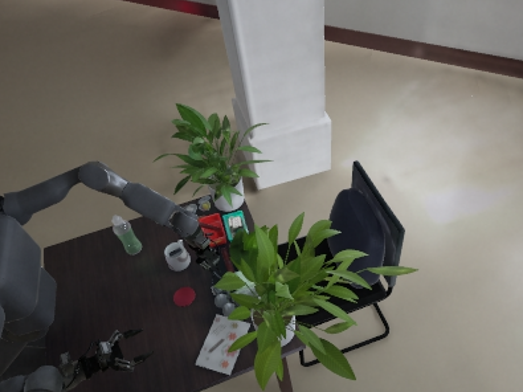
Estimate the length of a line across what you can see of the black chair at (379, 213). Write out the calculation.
Real size ≈ 48.9 cm
Edges: (358, 160), (399, 262)
Size in pixels = √((399 - 358)² + (262 - 160)²) = 110 px
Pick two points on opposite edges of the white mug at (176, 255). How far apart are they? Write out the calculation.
Real size ≈ 12.5 cm
Edges: (171, 243), (183, 269)
Size in pixels = √((183 - 171)² + (269 - 243)²) = 29 px
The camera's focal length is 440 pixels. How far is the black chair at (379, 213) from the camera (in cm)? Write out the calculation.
Depth = focal length · real size / size in pixels = 440 · 48.9 / 110 = 195.6 cm
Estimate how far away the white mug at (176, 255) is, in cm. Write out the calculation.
Depth = focal length · real size / size in pixels = 440 · 12.5 / 29 = 189.7 cm
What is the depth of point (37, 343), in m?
2.17
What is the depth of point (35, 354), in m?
1.91
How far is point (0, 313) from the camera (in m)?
1.27
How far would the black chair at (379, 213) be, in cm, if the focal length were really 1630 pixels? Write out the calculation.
Depth = focal length · real size / size in pixels = 1630 · 48.9 / 110 = 724.6 cm
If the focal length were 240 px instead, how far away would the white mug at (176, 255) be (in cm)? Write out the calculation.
Depth = focal length · real size / size in pixels = 240 · 12.5 / 29 = 103.4 cm
